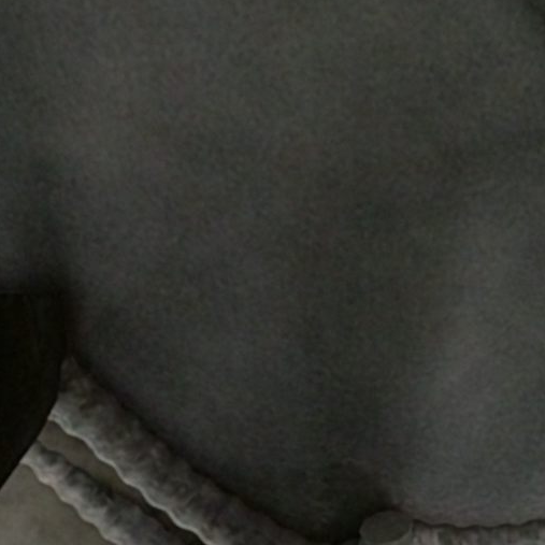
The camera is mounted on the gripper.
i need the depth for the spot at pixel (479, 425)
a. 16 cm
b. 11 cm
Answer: b
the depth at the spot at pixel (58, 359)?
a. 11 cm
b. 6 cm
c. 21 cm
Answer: a
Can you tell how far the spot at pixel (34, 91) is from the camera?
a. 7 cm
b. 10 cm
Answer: b
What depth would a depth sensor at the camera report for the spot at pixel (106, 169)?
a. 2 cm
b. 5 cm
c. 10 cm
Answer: c
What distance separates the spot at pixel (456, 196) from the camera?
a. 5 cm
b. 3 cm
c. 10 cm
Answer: c
